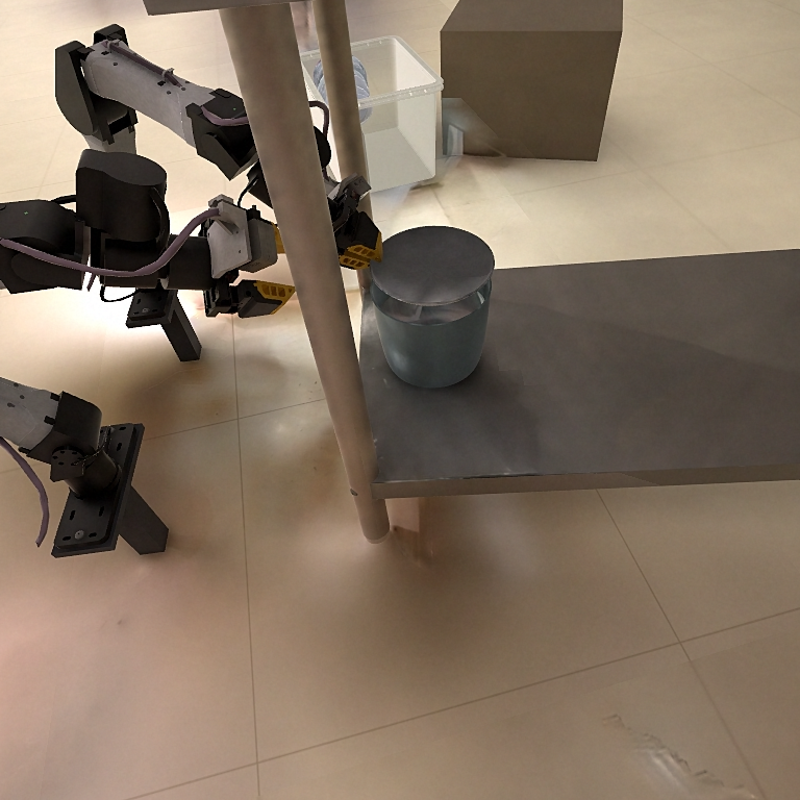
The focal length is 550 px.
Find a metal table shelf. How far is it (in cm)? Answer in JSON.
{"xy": [556, 342], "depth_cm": 92.0}
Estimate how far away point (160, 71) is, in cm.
68.3
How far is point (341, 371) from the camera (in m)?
0.594
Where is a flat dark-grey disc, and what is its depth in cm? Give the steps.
Position in the image: (432, 276)
Endpoints: (370, 266), (494, 266)
Size in pixels = 494 - 370 = 124 px
True size ≈ 17.7 cm
Distance = focal length · true size / size in pixels = 550 · 17.7 / 124 = 78.5 cm
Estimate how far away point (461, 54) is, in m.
1.533
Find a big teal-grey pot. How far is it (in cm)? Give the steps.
Position in the image: (444, 350)
Endpoints: (379, 333), (485, 332)
Size in pixels = √((485 - 379)² + (333 - 332)²) = 106 px
True size ≈ 15.8 cm
Distance = focal length · true size / size in pixels = 550 · 15.8 / 106 = 82.0 cm
